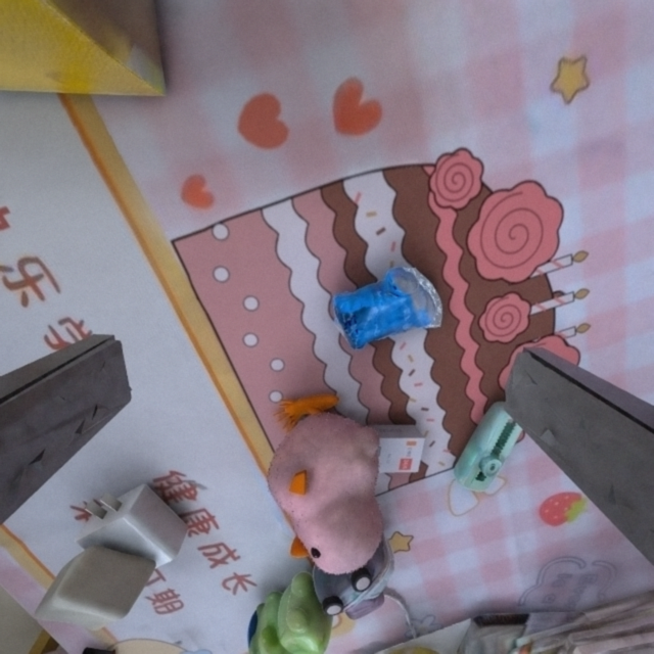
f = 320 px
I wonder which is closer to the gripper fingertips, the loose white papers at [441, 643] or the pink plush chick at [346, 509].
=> the pink plush chick
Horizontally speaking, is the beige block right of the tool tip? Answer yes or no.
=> no
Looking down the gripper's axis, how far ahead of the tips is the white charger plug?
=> roughly 91 millimeters
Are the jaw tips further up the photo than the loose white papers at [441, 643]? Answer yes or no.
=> yes
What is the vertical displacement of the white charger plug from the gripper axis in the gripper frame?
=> down 146 millimeters
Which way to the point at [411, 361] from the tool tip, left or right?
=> right
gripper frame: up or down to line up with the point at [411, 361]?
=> down
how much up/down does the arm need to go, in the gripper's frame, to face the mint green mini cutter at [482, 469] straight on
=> down 126 millimeters
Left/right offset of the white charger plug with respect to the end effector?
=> left 115 millimeters
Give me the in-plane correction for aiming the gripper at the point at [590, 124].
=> right 140 millimeters, then up 80 millimeters
